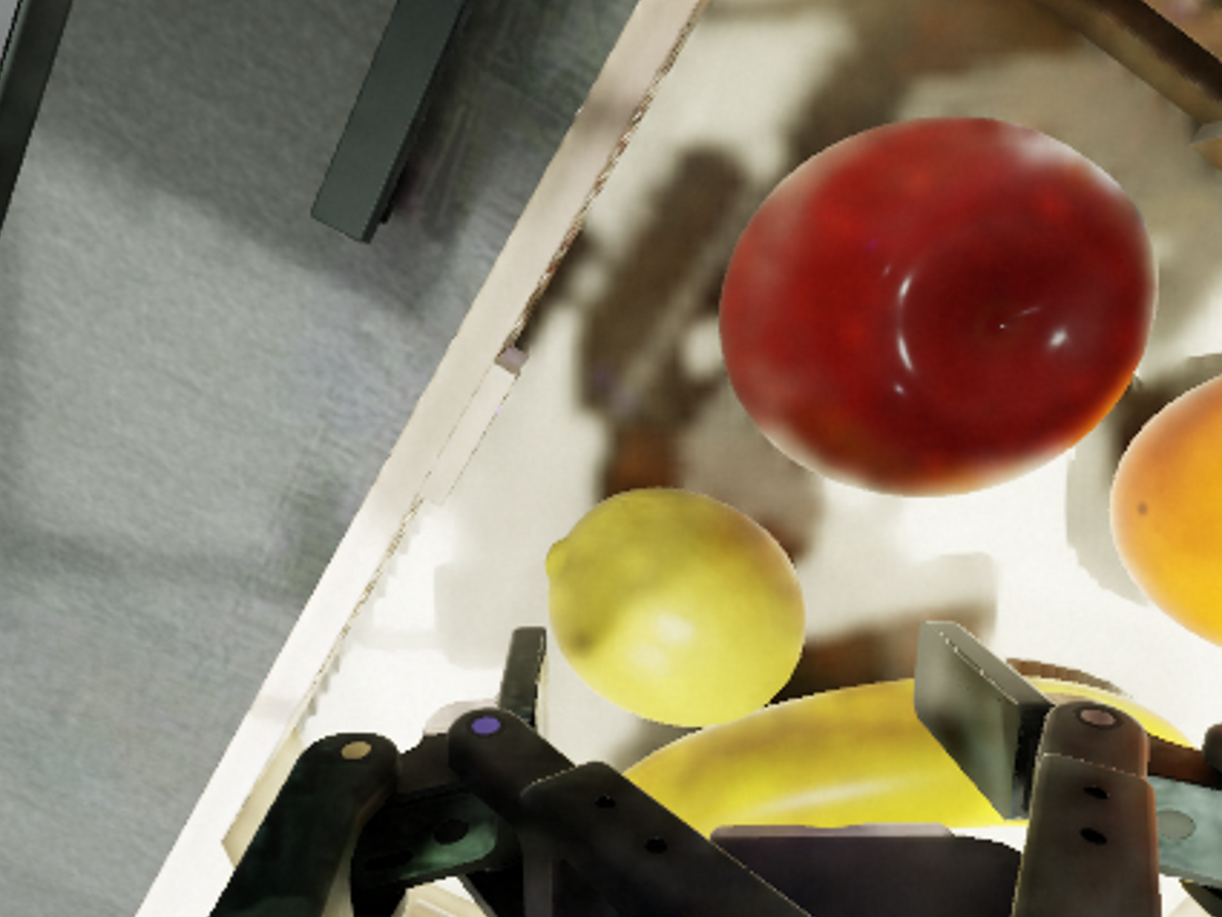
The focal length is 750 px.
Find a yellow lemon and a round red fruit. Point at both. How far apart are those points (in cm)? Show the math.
Yellow lemon: pixel (616, 605), depth ≈ 15.6 cm
Round red fruit: pixel (915, 334), depth ≈ 12.1 cm
Gap in the image plane ≈ 6.7 cm
Depth gap = 15.6 - 12.1 = 3.5 cm
Straight-line distance = √(gap in the image plane² + depth gap²) = √(6.7² + 3.5²) = 7.6 cm
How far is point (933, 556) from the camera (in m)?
0.205
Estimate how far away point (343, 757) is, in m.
0.106
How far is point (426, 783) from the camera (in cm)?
10.9
